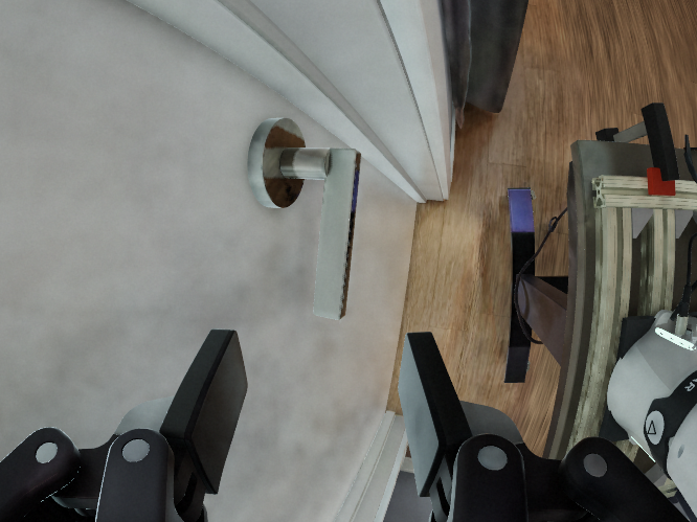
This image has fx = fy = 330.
Query: how much do i slide the jaws over and up or down so they're lined up on the spot at (x=28, y=64)
[cm]
Result: left: 10.4; up: 9.9
Query: tell me up or down in the wrist image to point at the spot at (x=130, y=10)
Result: up
Query: How much do the fingers need to go left or right to get in line with the spot at (x=173, y=222)? [cm]
Result: left: 8.0
Query: L/R offset to the spot at (x=130, y=10) from the tips? [cm]
Result: left: 8.7
Query: Looking down the gripper's axis, how far ahead of the tips is the spot at (x=130, y=10)? [cm]
Result: 5.9
Query: What's the remaining forward stroke to the spot at (x=28, y=64)? [cm]
Result: 1.4
Query: Along the approach direction, how far must the gripper still advance to reach the spot at (x=173, y=222)? [cm]
Result: 7.9
